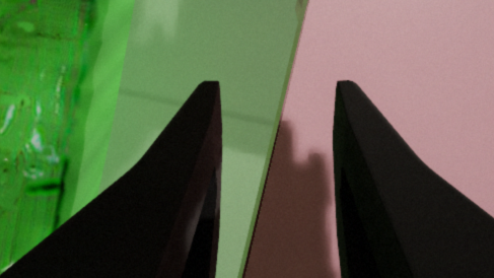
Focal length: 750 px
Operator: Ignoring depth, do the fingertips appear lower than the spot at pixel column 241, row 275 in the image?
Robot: No.
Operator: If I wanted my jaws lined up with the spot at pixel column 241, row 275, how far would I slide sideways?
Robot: With respect to the gripper tips, the lateral displacement of the spot at pixel column 241, row 275 is 1.1cm left.
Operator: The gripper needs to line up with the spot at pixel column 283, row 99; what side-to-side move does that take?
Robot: Centering the tool tip on the spot at pixel column 283, row 99 calls for a sideways translation of 0.3cm right.
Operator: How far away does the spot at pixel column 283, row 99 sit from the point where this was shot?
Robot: Along the camera's viewing axis, the spot at pixel column 283, row 99 is 23.9cm out.
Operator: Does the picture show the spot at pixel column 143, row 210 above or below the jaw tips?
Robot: The spot at pixel column 143, row 210 appears below the jaw tips in the picture.
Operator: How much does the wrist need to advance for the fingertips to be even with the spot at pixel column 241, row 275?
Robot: Depth-wise, along the approach, the spot at pixel column 241, row 275 lies in front of the fingers by 5.5cm.
